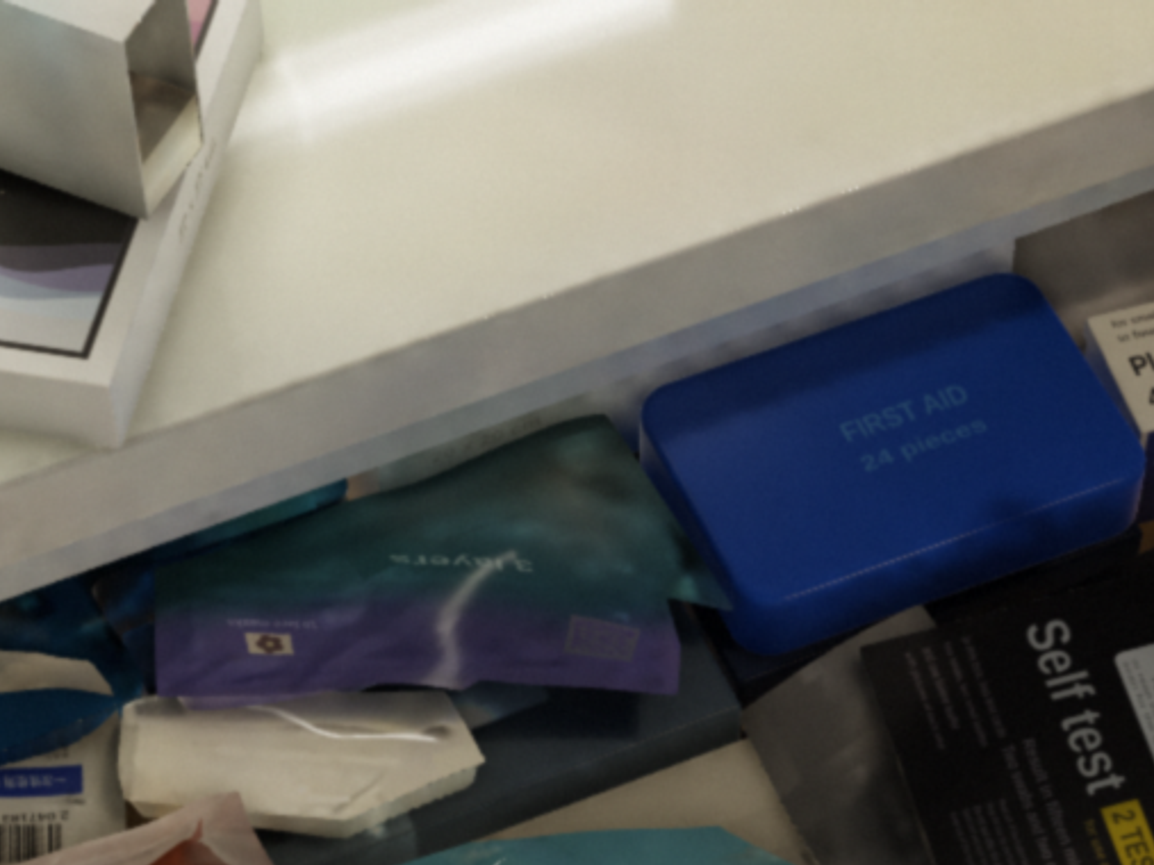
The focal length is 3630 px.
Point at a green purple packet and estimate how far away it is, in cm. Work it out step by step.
Pixel: (438, 570)
Endpoints: (155, 571), (698, 551)
Size in pixels = √((698 − 155)² + (571 − 551)²) = 543 px
True size ≈ 18.7 cm
Distance from the camera = focal length × true size ÷ size in pixels = 3630 × 18.7 ÷ 543 = 125.0 cm
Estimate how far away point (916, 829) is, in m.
1.203
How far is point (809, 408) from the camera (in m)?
1.275
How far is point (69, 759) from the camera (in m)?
1.228
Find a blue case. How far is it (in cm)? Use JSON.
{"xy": [927, 499], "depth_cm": 125.1}
